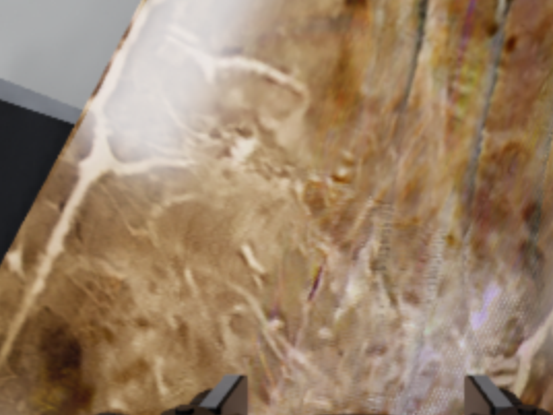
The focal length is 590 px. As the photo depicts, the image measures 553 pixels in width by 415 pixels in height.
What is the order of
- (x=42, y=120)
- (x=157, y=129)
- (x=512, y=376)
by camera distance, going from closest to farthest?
(x=512, y=376)
(x=157, y=129)
(x=42, y=120)

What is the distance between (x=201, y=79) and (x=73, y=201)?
0.270 ft

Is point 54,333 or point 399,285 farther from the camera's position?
point 54,333

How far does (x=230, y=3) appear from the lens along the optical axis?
281 mm

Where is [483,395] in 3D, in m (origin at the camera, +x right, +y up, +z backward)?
(0.059, -0.054, -0.163)

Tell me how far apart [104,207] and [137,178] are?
2.0 centimetres

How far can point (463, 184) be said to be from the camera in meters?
0.264

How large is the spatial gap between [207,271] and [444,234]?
0.111 m

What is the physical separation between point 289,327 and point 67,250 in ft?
0.359

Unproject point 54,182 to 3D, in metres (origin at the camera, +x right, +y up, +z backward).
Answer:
(-0.102, 0.012, -0.291)

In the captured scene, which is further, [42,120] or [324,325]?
[42,120]

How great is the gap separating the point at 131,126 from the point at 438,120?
144mm

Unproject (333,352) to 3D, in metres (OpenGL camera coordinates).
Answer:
(0.027, -0.067, -0.271)

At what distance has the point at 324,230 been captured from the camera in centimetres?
27.3

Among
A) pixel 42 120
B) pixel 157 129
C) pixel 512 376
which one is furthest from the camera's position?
pixel 42 120

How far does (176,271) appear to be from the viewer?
282 mm

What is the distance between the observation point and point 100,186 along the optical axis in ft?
0.945

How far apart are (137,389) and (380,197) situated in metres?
0.143

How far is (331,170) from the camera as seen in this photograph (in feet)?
0.895

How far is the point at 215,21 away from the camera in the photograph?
11.09 inches

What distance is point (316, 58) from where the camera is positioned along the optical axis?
0.275 metres

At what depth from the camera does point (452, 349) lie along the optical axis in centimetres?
26.3
